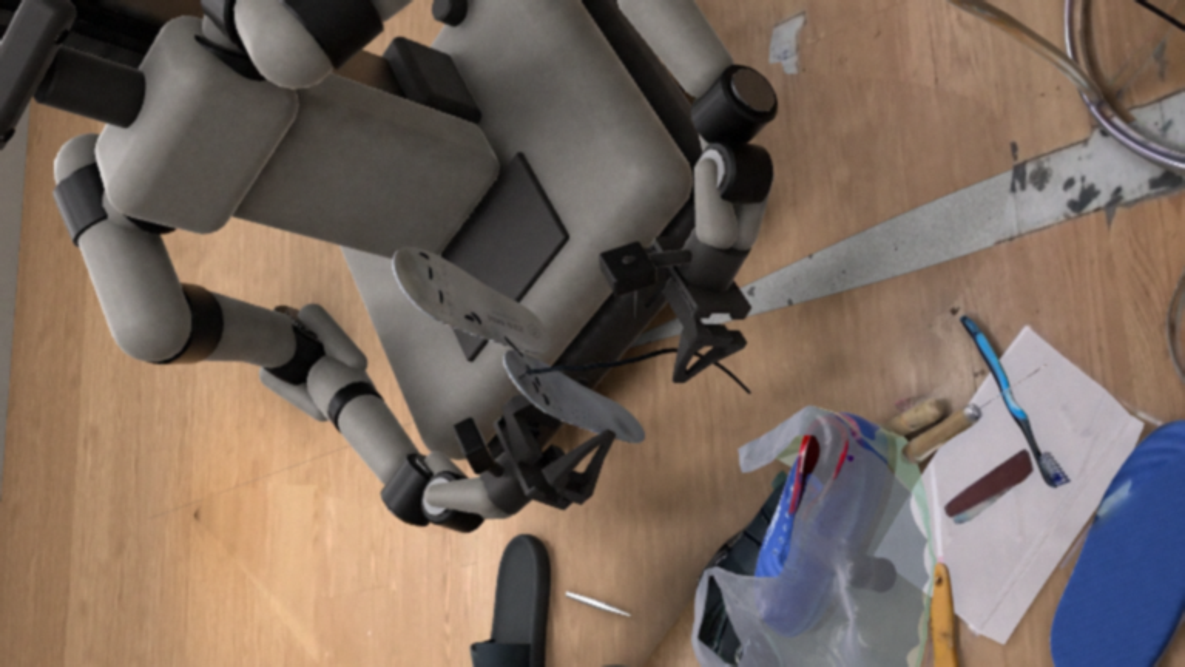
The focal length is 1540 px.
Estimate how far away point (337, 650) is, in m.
2.16
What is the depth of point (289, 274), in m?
2.44
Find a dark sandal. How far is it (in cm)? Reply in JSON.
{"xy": [514, 636], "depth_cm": 186.7}
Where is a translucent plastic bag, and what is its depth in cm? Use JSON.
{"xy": [860, 534], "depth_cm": 145.2}
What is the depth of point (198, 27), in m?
1.50
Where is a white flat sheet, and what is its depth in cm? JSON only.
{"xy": [989, 568], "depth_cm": 142.7}
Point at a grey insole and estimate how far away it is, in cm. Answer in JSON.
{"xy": [454, 297], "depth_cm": 146.7}
